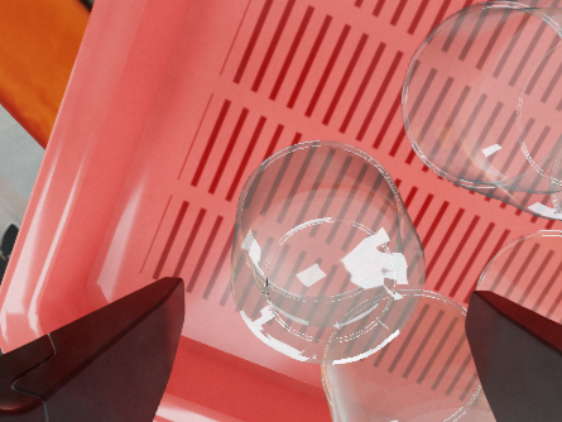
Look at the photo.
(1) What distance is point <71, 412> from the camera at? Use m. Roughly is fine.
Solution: 0.06 m
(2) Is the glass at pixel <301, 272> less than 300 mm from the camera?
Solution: yes
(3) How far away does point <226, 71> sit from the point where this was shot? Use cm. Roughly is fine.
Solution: 15 cm
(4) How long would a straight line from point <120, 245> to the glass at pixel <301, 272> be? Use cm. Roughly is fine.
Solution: 7 cm
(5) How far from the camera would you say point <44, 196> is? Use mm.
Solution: 139 mm
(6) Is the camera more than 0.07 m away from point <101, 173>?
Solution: yes
